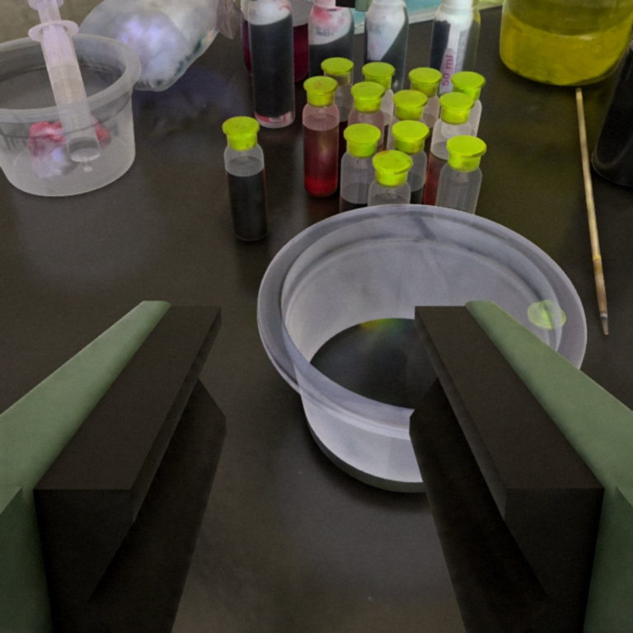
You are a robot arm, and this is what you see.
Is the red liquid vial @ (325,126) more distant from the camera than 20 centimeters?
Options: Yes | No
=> Yes
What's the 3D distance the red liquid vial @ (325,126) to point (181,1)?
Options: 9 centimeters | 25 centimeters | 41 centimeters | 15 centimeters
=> 15 centimeters
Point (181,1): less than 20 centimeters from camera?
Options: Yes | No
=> No
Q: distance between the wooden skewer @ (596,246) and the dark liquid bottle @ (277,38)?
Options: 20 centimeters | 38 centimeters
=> 20 centimeters
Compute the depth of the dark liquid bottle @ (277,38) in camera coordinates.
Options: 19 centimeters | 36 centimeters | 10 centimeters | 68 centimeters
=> 36 centimeters
